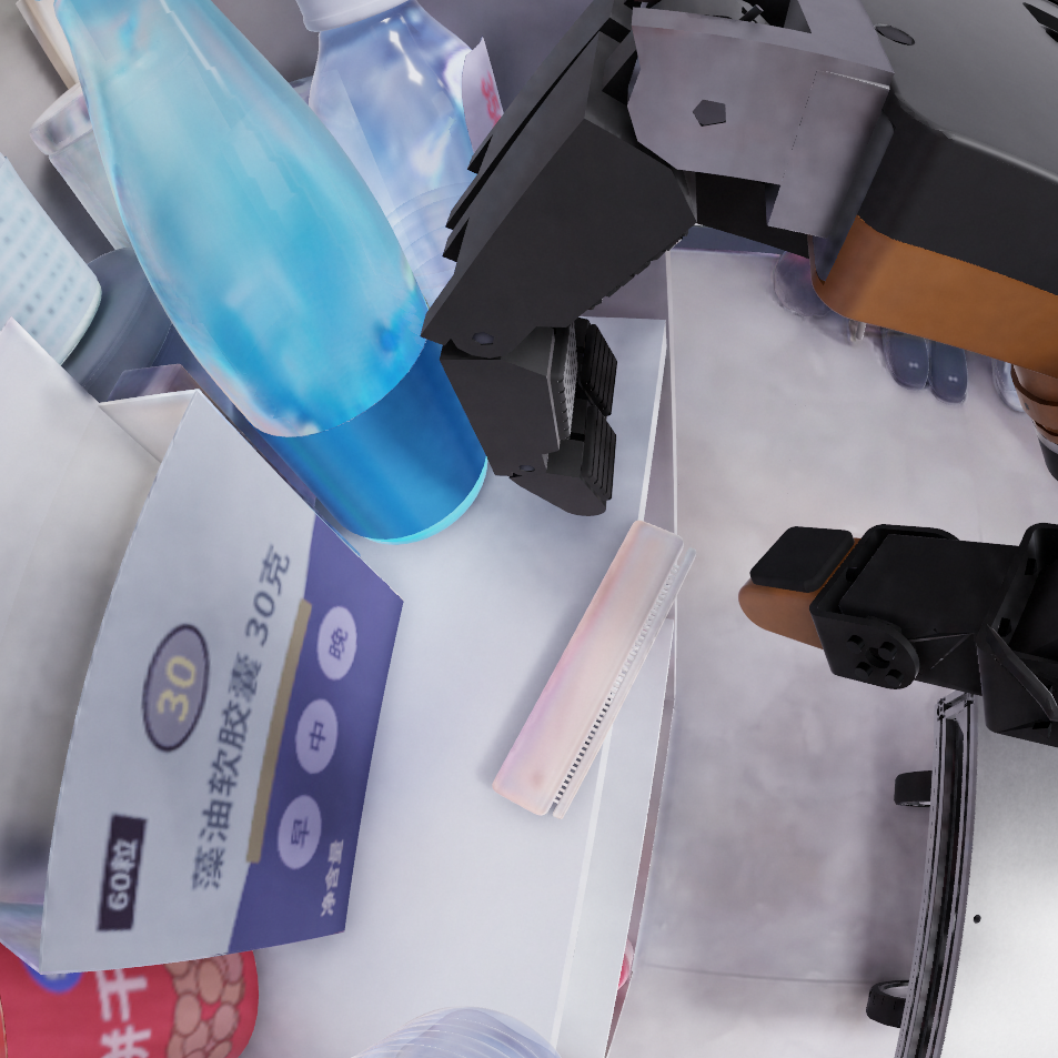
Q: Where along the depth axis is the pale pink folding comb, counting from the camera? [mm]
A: 199
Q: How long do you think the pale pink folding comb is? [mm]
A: 98
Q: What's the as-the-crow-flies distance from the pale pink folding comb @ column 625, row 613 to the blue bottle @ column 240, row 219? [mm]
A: 152
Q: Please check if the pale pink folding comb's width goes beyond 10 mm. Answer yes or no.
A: Yes
